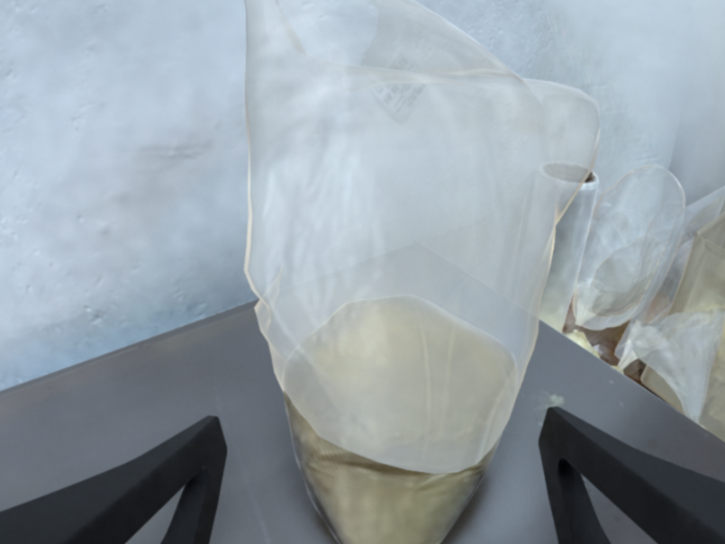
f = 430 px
As seen in the photo, which lies farther from the camera: point column 448, row 518 or point column 54, row 469?
(1) point column 54, row 469
(2) point column 448, row 518
Answer:
1
As seen in the photo, which lies farther from the camera: point column 230, row 504 or point column 55, row 392?
(1) point column 230, row 504
(2) point column 55, row 392
Answer:
2
Give me the depth of point column 167, row 411.
(1) 13 in
(2) 7 in
Answer:
2
Under 10 in from the camera, point column 539, row 411?
(1) No
(2) Yes
Answer:
2
Does the gap between the lens and point column 249, row 454 exceed 10 in?
(1) Yes
(2) No
Answer:
2
